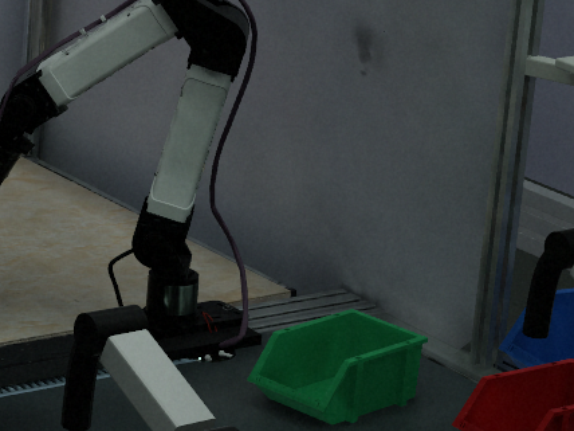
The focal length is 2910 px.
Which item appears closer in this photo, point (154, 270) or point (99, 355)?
point (99, 355)

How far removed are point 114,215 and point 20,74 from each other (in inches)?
23.31

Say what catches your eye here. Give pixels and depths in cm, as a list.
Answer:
- green bin [331, 386]: 334.6 cm

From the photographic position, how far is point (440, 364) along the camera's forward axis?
3.604 metres

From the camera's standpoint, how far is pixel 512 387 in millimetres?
3354

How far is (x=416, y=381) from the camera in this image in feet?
11.396

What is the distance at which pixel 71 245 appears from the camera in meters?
3.892

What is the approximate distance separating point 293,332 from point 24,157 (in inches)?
38.02

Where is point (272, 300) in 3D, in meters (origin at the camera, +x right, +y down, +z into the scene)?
(-0.018, 0.110, 3.778)

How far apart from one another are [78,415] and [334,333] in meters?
0.844

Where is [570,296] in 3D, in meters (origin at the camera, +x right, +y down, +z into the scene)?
(0.346, 0.098, 3.572)

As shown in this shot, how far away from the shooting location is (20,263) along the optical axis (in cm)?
380.0

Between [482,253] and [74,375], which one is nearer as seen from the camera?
[74,375]

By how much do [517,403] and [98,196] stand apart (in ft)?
3.091

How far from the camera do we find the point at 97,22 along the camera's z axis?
349.6cm

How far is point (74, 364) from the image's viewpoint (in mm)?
2674

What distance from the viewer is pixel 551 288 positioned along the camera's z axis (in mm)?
3034
